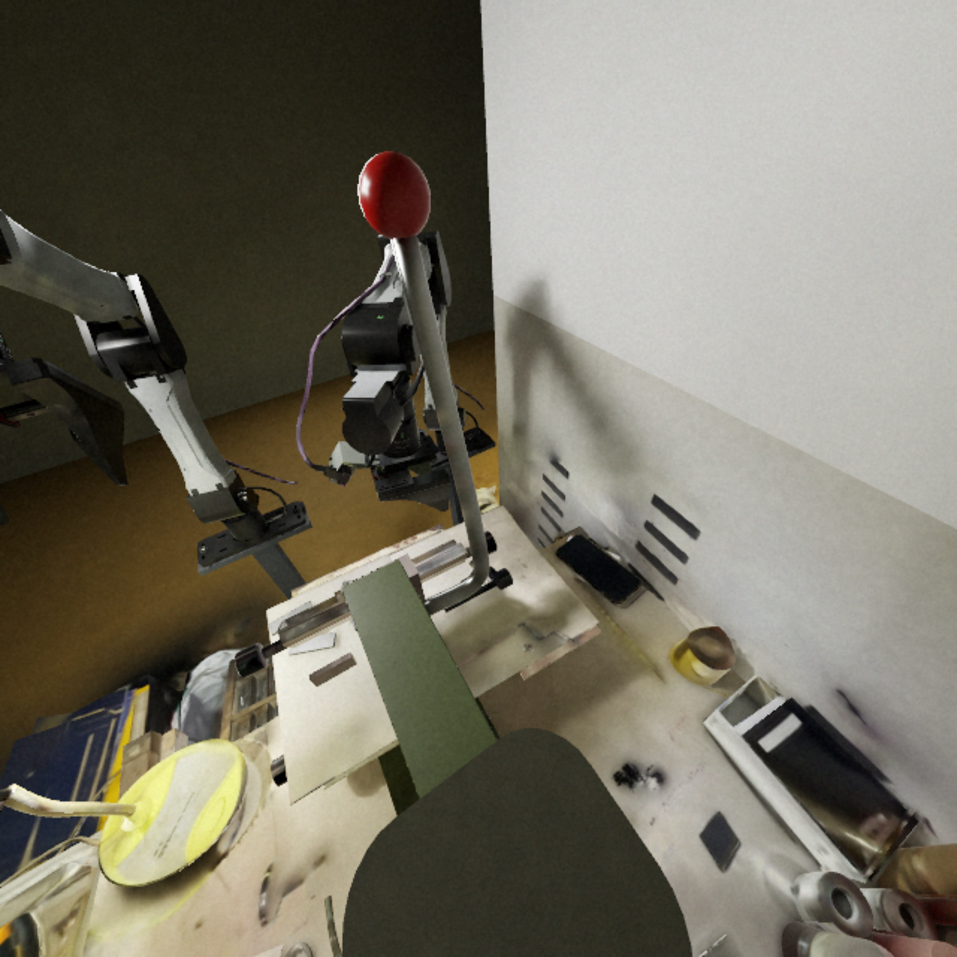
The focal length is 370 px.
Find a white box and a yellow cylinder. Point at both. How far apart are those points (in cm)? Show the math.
White box: pixel (755, 731), depth ≈ 51.8 cm
Yellow cylinder: pixel (703, 667), depth ≈ 58.3 cm
Offset in the image plane ≈ 6.5 cm
Depth offset = 58.3 - 51.8 = 6.5 cm
Total distance = √(offset in the image plane² + depth offset²) = √(6.5² + 6.5²) = 9.2 cm
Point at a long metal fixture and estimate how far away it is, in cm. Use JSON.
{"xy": [323, 612], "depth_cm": 47.4}
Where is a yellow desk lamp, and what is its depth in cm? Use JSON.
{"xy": [193, 791], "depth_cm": 54.6}
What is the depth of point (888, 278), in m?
0.31
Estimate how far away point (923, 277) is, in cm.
29.1
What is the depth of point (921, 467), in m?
0.33
